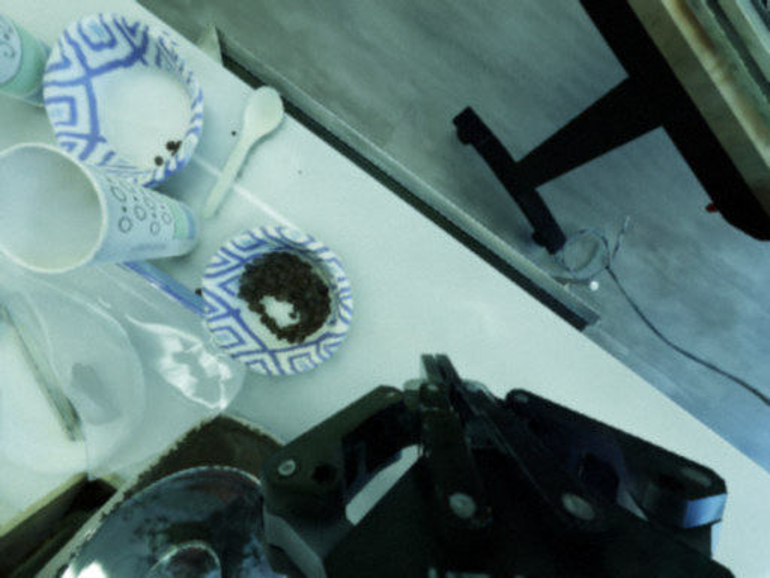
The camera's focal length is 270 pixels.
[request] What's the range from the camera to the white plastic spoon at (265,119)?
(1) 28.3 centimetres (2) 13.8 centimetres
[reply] 1
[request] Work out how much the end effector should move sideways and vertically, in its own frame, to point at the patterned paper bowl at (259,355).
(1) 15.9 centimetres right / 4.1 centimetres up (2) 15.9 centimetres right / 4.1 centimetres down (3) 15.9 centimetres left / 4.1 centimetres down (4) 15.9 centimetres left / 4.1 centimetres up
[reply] 3
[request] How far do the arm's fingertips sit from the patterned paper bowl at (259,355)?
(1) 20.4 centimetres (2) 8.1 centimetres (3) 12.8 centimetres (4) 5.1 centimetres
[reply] 1
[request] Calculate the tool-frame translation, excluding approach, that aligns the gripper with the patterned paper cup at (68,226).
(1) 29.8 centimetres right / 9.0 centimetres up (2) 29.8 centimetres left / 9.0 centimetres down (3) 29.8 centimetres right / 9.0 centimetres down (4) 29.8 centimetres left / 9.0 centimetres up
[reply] 4
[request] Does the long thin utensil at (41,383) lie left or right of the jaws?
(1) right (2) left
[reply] 2
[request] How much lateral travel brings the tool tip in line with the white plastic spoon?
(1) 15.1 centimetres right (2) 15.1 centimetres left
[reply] 2
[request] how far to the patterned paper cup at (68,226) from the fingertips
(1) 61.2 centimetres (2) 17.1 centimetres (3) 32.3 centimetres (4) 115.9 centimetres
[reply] 3
